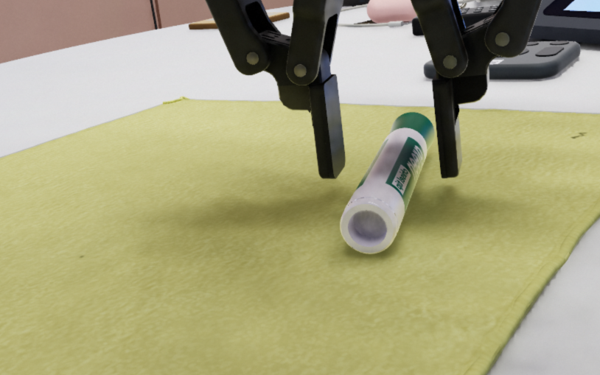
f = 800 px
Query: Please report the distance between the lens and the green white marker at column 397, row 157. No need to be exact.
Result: 29 cm
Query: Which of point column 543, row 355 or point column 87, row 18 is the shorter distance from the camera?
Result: point column 543, row 355
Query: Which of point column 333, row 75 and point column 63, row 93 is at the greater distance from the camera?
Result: point column 63, row 93
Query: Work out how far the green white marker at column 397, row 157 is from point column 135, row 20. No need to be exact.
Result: 177 cm
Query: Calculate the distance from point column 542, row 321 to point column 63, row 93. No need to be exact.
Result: 50 cm
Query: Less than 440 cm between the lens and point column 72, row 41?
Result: yep
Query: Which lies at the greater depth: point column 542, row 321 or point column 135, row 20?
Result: point column 135, row 20
